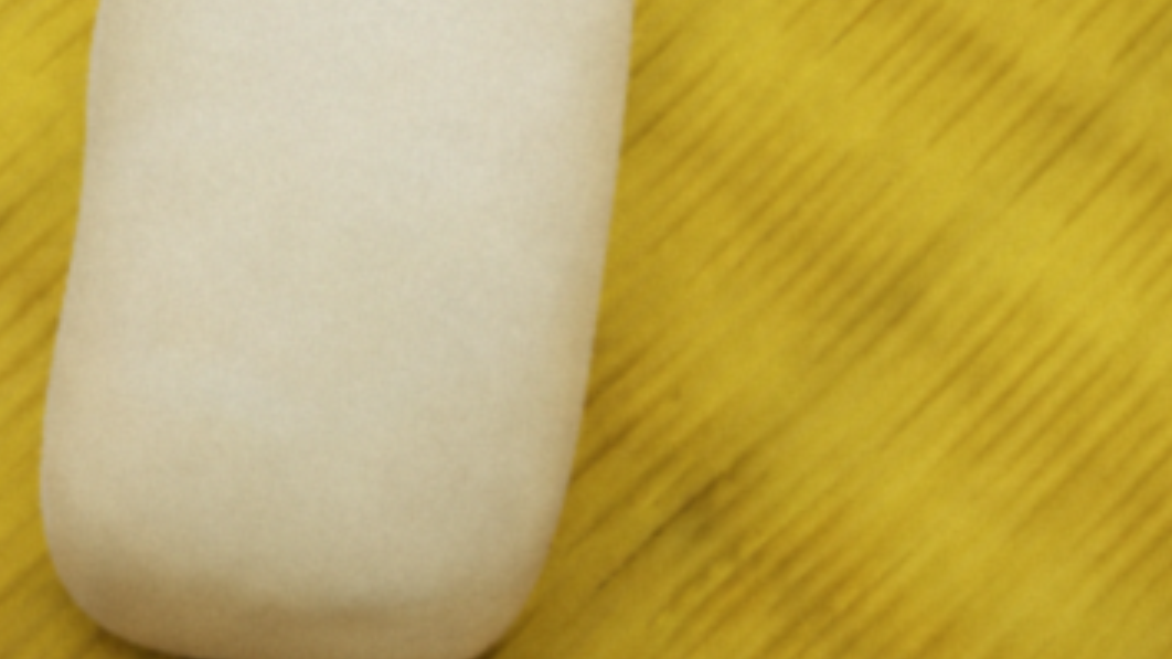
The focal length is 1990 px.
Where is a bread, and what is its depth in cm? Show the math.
Location: (279, 94)
Edges: (86, 164), (609, 231)
Apparent span = sqrt((609 - 86)^2 + (231 - 164)^2) = 527 px
Real span ≈ 5.7 cm
Distance = focal length * real span / apparent span = 1990 * 5.7 / 527 = 21.5 cm
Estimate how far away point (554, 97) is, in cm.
20.8
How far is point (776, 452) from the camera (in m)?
0.23
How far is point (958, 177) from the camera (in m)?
0.24
